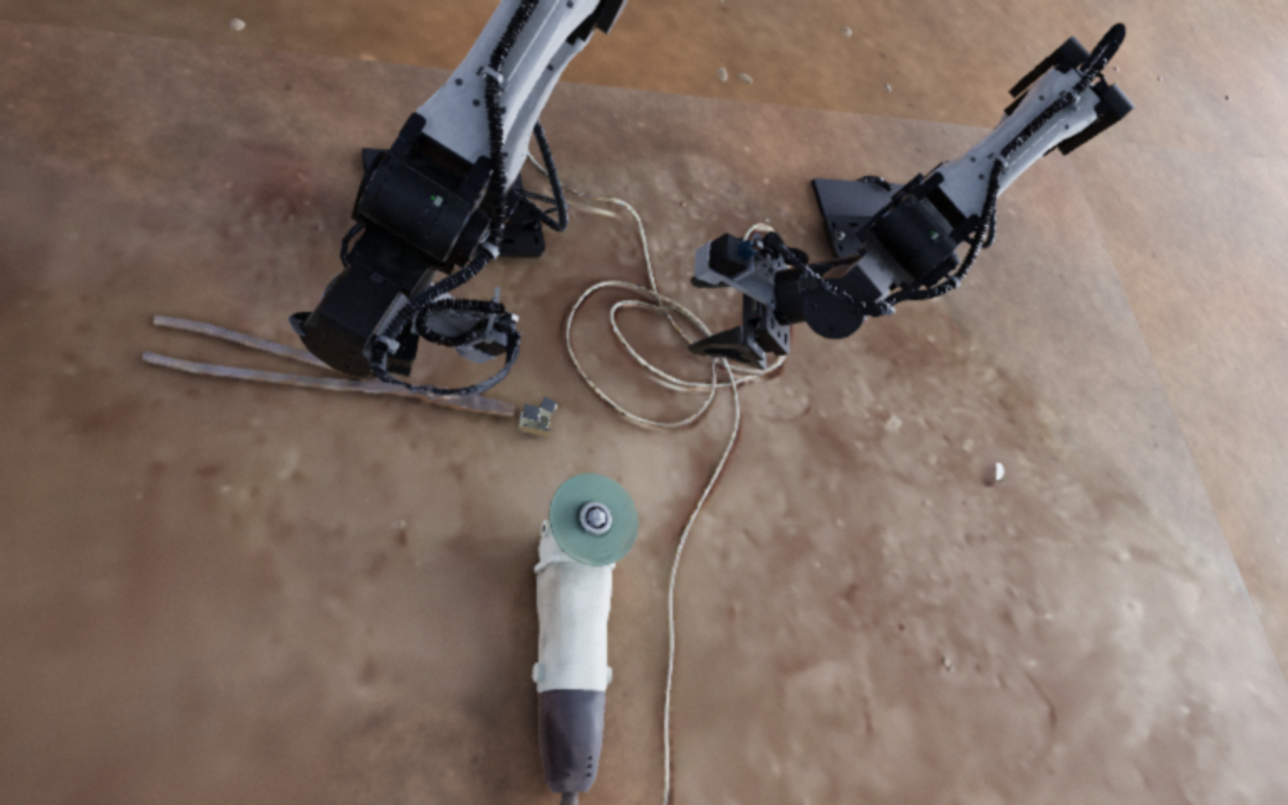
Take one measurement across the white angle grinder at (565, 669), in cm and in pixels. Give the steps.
Real span: about 28.6 cm
Endpoints: (546, 783), (598, 474)
Apparent span = sqrt((598 - 546)^2 + (783 - 474)^2) = 313 px
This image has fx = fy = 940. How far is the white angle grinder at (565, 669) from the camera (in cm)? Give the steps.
Distance = focal length * real span / apparent span = 940 * 28.6 / 313 = 85.9 cm
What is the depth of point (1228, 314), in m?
1.65
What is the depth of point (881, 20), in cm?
154.3
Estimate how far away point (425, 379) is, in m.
0.98
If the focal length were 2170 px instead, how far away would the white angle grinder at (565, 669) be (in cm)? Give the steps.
Distance = focal length * real span / apparent span = 2170 * 28.6 / 313 = 198.3 cm
